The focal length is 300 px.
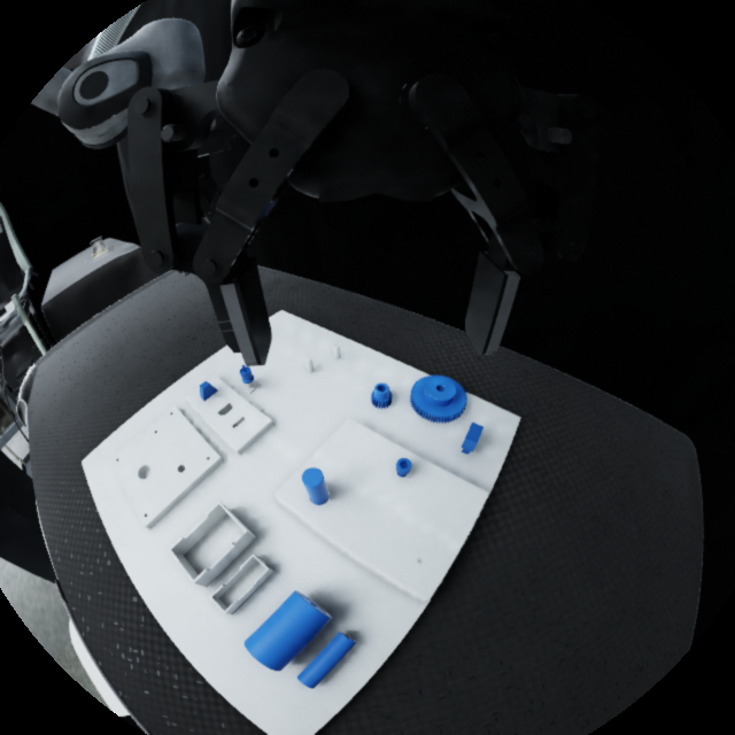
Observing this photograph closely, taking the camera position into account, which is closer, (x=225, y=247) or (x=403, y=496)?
(x=225, y=247)

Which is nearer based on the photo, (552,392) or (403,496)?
(403,496)

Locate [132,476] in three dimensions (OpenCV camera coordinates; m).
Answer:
(-0.248, 0.114, 0.227)

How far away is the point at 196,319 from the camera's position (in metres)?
0.466

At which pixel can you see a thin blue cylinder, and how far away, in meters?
(322, 665), 0.123 meters

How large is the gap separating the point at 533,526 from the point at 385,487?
143 millimetres

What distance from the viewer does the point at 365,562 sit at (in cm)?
18.4

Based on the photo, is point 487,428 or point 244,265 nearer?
point 244,265

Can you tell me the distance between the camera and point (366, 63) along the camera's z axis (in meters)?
0.044

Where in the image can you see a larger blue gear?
[432, 403]

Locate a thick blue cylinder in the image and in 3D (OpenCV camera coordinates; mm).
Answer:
[276,647], at (-58, 177, 121)

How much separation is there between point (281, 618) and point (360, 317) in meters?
0.399

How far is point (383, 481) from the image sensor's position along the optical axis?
235 mm

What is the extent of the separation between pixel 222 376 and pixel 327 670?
0.338 m

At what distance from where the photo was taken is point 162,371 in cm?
36.7

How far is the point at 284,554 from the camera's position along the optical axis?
198mm

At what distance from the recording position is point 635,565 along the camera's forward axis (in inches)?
6.09

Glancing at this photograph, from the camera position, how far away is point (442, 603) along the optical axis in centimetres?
17.1

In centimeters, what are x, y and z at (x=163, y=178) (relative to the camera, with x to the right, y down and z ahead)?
(-5.6, -5.2, 5.6)

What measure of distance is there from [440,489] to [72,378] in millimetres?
631
